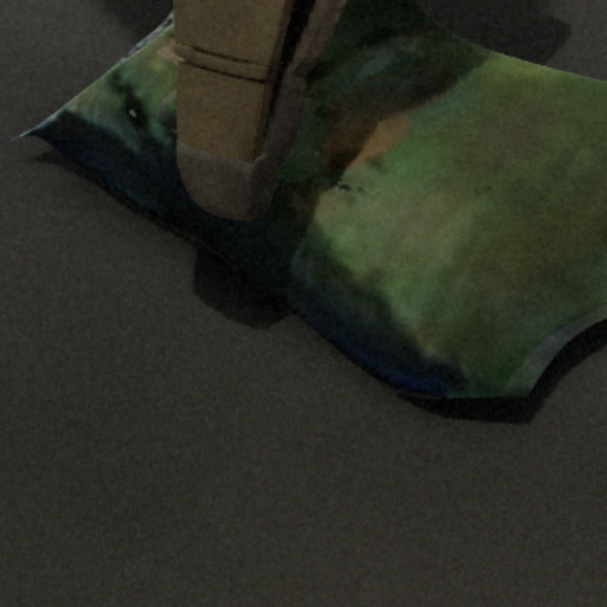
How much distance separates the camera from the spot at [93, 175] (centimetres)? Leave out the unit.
98.7
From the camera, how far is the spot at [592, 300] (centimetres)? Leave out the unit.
93.9
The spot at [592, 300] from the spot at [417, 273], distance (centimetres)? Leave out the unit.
5.5
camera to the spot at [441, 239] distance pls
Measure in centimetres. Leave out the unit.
93.3
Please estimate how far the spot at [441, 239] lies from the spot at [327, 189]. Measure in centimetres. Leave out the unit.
3.8
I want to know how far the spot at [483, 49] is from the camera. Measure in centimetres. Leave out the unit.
99.2
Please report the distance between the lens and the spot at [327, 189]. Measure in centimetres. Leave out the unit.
94.1
